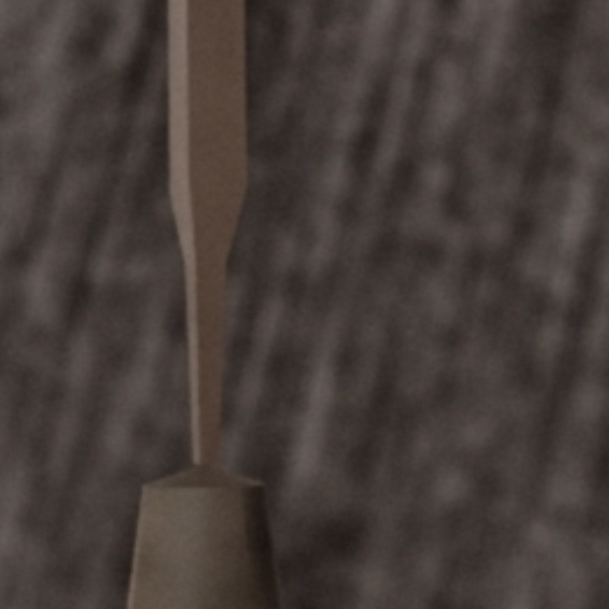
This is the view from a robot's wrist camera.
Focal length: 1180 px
**Question:** What distance is the spot at pixel 255,570 from the camera at? Answer in centimeters. No need to be exact. Return JSON.
**Answer:** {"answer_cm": 11}

**Question:** Given 14cm, is the spot at pixel 190,598 nearer the camera than that? Return JSON.
**Answer:** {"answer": true}

**Question:** what is distance of the spot at pixel 185,129 to the camera
Answer in centimeters. No need to be exact. Return JSON.
**Answer:** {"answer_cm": 12}

**Question:** Guess how far the spot at pixel 201,85 is from the lens. Answer in centimeters. No need to be exact. Return JSON.
**Answer:** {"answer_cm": 12}

